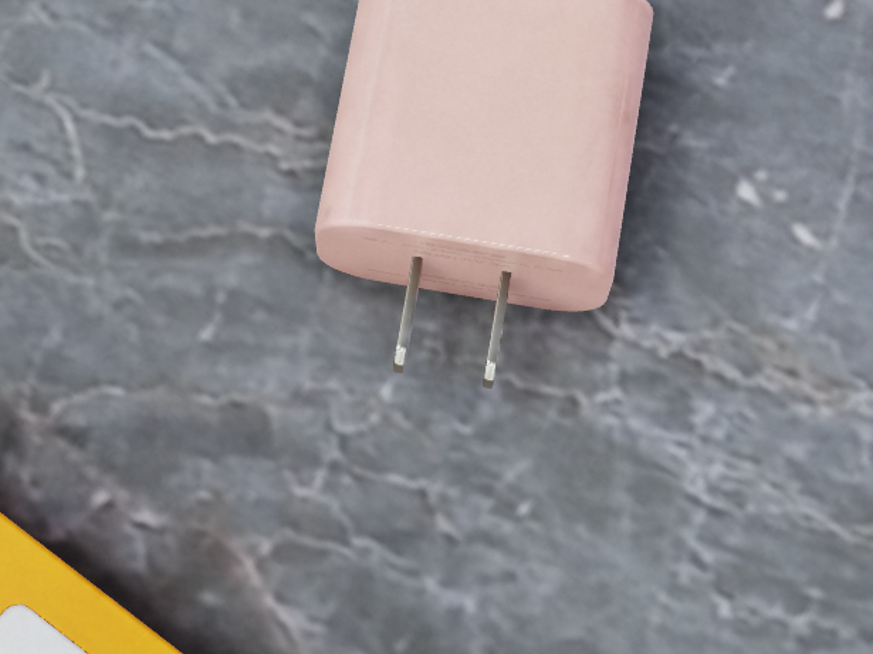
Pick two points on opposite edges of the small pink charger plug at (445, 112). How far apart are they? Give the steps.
Real span ≈ 4.2 cm
Opposite edges: (340, 95), (632, 144)
Span in pixels = √((632 - 340)² + (144 - 95)²) = 296 px
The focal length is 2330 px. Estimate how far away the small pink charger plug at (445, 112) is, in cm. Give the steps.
Depth = focal length · real span / span in pixels = 2330 · 4.2 / 296 = 33.1 cm
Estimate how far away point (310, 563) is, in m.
0.33
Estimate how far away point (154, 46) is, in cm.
35.7
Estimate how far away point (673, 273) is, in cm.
34.6
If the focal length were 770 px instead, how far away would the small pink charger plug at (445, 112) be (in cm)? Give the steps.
Depth = focal length · real span / span in pixels = 770 · 4.2 / 296 = 10.9 cm
